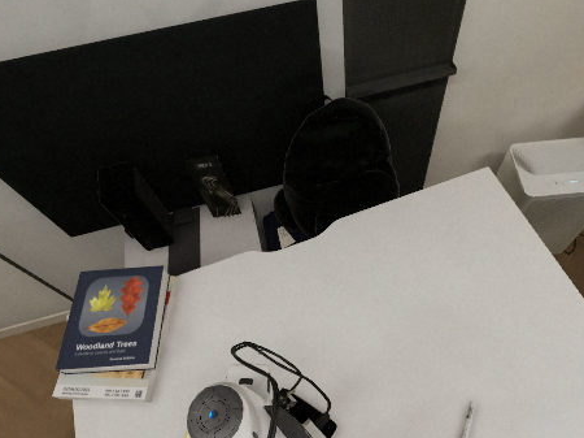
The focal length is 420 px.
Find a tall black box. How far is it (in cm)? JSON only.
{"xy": [138, 206], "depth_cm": 112.9}
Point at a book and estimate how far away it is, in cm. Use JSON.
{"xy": [127, 312], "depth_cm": 96.4}
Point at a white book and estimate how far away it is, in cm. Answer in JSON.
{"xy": [73, 389], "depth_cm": 93.0}
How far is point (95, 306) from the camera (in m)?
0.97
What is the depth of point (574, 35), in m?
1.26
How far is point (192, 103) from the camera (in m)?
1.06
